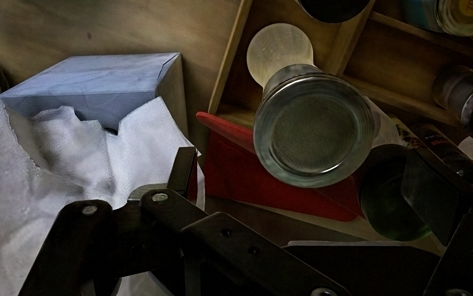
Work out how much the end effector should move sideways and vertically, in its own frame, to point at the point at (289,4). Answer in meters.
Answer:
Right: 0.026 meters, up: 0.052 meters
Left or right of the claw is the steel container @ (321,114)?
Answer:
Right
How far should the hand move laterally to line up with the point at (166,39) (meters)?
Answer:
Left: 0.090 meters
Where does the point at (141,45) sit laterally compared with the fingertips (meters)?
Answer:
Left: 0.115 meters
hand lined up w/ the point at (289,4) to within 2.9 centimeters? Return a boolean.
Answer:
False
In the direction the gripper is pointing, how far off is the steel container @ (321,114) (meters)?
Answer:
Approx. 0.031 meters
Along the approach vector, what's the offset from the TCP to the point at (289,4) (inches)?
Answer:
Approx. 8.6 inches
